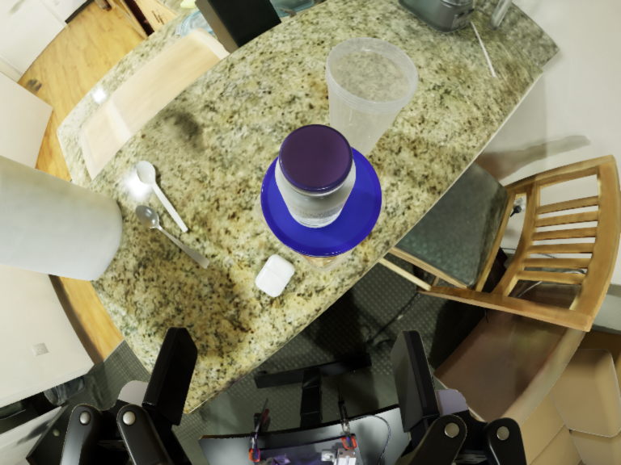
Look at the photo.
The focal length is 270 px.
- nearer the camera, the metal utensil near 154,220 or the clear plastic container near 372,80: clear plastic container
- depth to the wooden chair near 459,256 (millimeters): 734
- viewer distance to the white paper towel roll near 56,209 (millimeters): 255
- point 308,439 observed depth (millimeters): 577
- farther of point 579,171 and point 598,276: point 579,171
